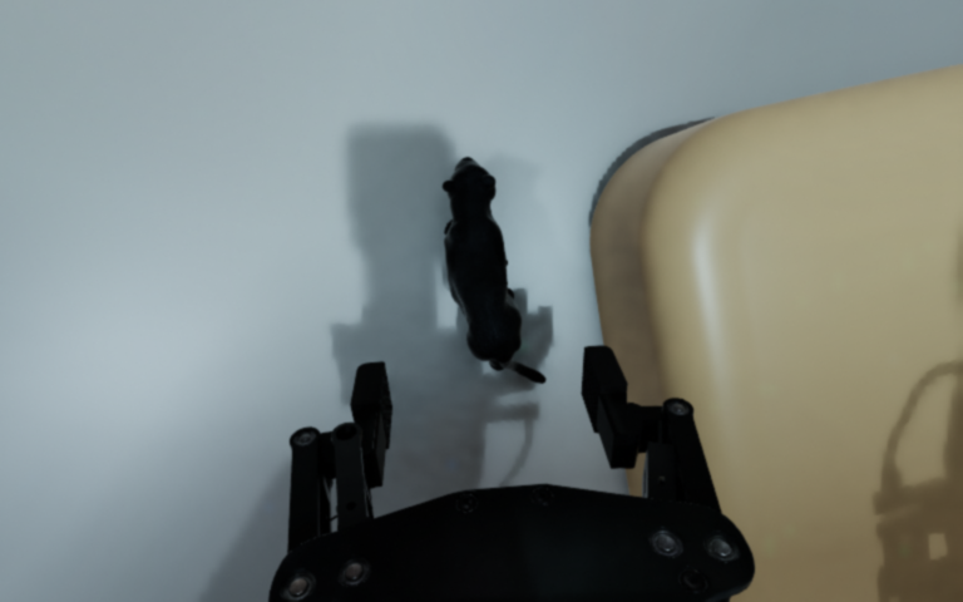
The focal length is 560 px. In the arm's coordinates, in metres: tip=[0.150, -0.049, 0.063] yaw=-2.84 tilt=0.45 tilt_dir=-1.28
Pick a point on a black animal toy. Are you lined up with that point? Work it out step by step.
Black animal toy: pixel (495, 332)
Where the gripper would land: (478, 345)
Error right in the image ≈ 0.007 m
Error up in the image ≈ 0.005 m
Image right, in the arm's axes = (cos(yaw), sin(yaw)) = (cos(-2.84), sin(-2.84)) = (-0.955, -0.297)
Image up, in the arm's axes = (-sin(yaw), cos(yaw)) = (0.297, -0.955)
Move = error right × image right + error up × image up = 0.007 × (-0.955, -0.297) + 0.005 × (0.297, -0.955) = (-0.005, -0.007) m
New position = tip + move = (0.150, -0.049) + (-0.005, -0.007) = (0.145, -0.056) m
Distance to move = √((-0.005)² + (-0.007)²) = 0.009 m
Lined up (within 0.02 m)? 0.009 < 0.02, so yes
